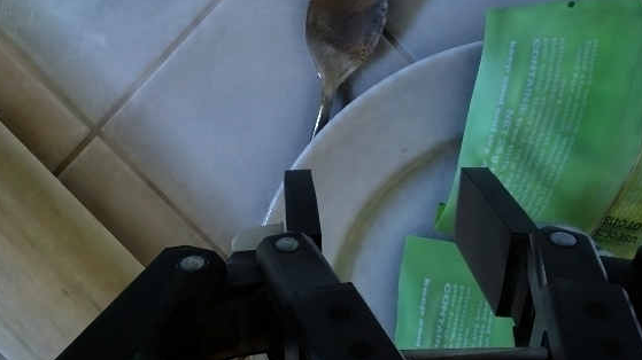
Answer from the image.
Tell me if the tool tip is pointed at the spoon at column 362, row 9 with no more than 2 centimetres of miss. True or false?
false

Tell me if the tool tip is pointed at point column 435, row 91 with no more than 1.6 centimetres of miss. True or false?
false

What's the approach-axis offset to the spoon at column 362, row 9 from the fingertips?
about 100 millimetres

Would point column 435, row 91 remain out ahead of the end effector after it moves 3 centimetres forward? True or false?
true

